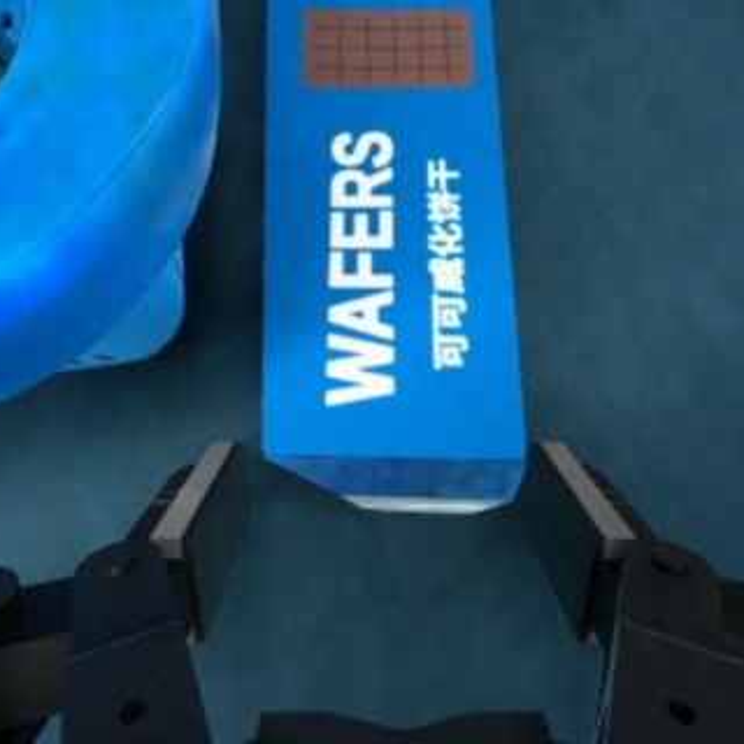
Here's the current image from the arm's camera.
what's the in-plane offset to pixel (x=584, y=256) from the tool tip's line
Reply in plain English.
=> Move 60 mm to the right and 46 mm up.
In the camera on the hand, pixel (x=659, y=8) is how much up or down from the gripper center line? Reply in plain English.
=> 124 mm up in the wrist view.
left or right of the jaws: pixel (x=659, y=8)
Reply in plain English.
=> Right, that's it.
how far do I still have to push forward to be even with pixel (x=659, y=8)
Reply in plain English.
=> 105 mm forward.
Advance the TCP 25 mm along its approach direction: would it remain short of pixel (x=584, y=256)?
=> Yes
